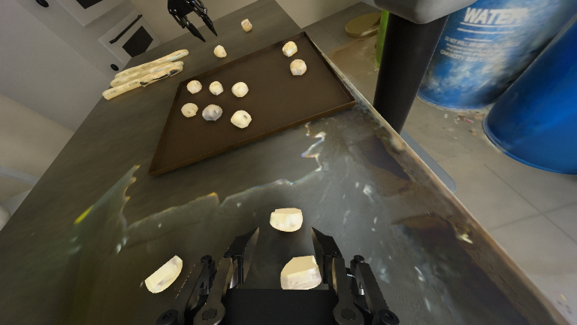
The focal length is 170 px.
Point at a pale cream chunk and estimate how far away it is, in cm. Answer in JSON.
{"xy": [289, 223], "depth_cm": 20.3}
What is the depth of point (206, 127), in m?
0.415
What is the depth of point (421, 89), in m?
1.411
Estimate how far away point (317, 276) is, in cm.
17.0
